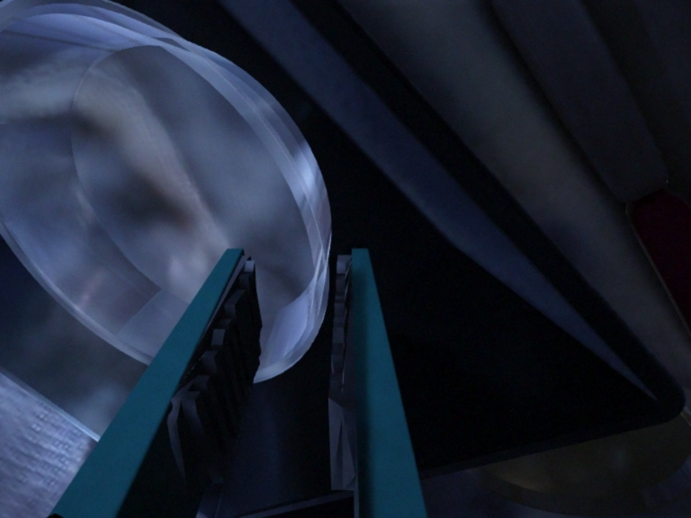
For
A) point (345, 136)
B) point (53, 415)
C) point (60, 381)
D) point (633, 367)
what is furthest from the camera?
point (53, 415)

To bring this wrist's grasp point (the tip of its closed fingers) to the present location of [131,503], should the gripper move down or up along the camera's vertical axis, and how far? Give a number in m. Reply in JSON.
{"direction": "down", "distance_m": 0.020}

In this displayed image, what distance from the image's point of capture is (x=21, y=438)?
19.3cm

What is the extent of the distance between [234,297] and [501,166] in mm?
85

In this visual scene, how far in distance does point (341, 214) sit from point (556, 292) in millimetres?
78

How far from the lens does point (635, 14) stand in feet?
0.249

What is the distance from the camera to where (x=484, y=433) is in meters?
0.093

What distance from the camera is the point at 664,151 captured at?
89 mm

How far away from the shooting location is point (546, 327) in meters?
0.090

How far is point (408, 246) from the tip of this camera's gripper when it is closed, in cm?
4.9

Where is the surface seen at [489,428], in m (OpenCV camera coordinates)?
(0.037, 0.043, 0.092)

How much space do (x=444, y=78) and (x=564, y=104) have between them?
0.103ft

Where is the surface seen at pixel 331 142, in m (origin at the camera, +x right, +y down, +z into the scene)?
(-0.004, -0.037, 0.116)

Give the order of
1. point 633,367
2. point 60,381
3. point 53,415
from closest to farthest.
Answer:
point 633,367
point 60,381
point 53,415

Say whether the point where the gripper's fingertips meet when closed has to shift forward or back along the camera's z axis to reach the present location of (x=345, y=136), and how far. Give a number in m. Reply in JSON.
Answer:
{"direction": "forward", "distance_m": 0.019}

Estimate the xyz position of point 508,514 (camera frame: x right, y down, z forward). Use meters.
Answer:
(0.089, 0.139, 0.196)

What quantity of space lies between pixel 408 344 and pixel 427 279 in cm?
2.4

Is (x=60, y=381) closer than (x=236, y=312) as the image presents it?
No

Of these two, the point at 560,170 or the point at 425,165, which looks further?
the point at 560,170

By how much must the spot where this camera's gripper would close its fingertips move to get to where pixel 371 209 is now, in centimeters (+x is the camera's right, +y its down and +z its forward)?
(2.1, -2.5, 3.0)

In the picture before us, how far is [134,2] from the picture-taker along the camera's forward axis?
0.111 meters

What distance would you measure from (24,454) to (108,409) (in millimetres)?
71

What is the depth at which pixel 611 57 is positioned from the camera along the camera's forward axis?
7.9 cm

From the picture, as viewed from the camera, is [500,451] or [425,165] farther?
[500,451]

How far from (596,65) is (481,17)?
3.0 centimetres

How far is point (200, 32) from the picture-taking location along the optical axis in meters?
0.110

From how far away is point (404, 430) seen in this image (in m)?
0.048
